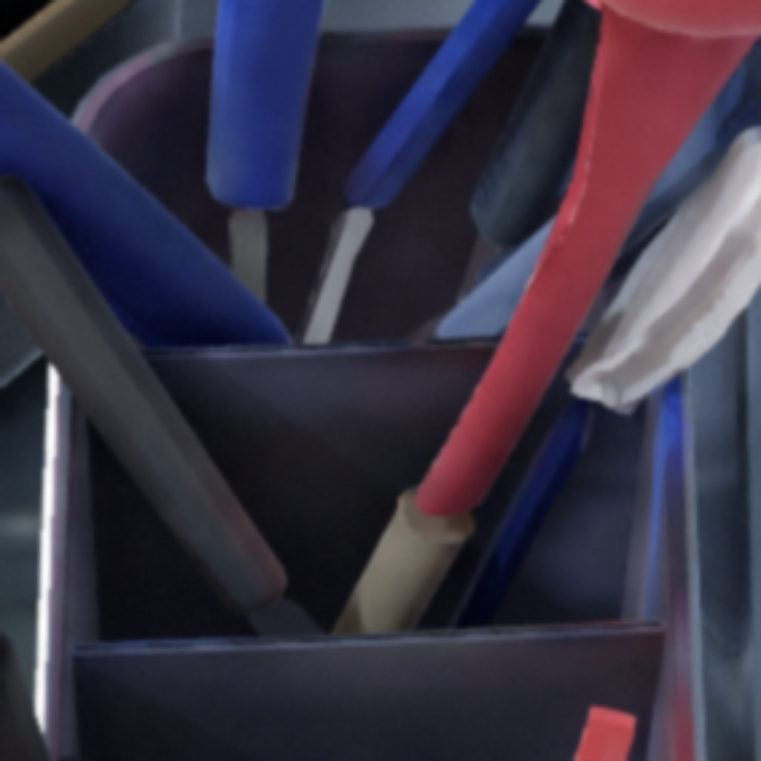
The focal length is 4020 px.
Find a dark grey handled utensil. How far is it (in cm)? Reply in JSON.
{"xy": [49, 302], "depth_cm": 49.4}
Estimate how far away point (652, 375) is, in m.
0.51
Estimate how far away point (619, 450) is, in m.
0.54
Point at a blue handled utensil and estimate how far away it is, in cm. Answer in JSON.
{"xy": [477, 28], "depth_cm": 53.3}
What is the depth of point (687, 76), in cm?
48.9
